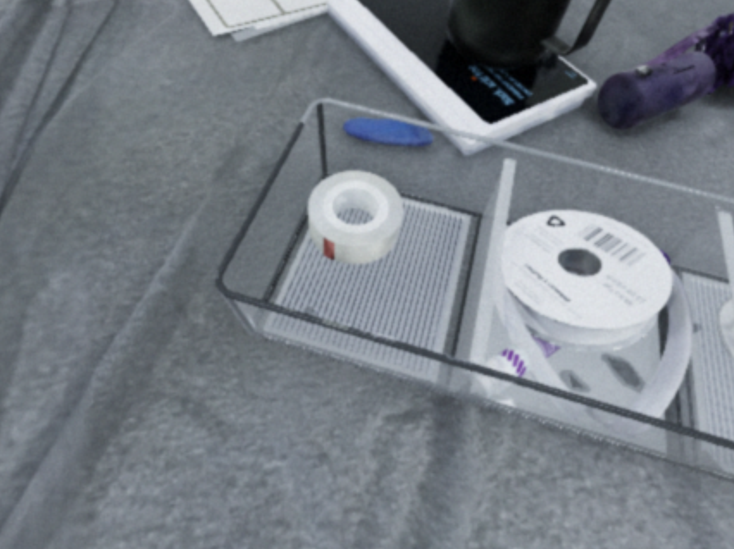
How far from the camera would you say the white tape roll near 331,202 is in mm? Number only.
249
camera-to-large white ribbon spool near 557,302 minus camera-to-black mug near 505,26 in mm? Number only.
-79
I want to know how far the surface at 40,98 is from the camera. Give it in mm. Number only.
305
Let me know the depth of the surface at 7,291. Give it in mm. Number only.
232
